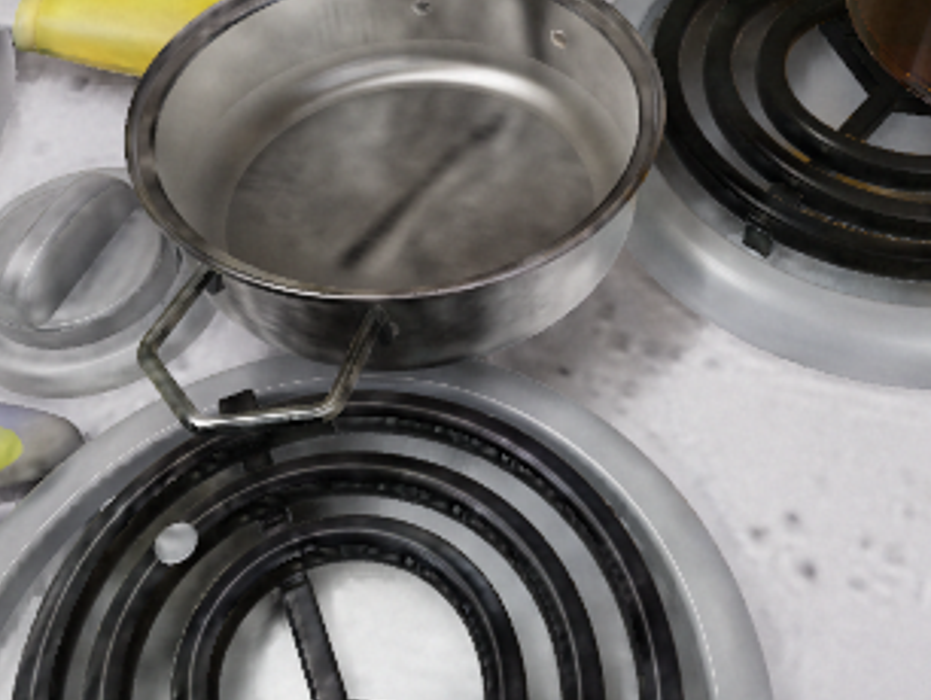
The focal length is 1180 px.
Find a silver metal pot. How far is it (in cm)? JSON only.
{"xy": [415, 138], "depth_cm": 25.0}
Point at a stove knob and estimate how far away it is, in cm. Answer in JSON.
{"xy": [47, 284], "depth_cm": 21.5}
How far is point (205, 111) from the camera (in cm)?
23.8
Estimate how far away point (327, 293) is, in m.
0.18
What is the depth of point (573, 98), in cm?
25.4
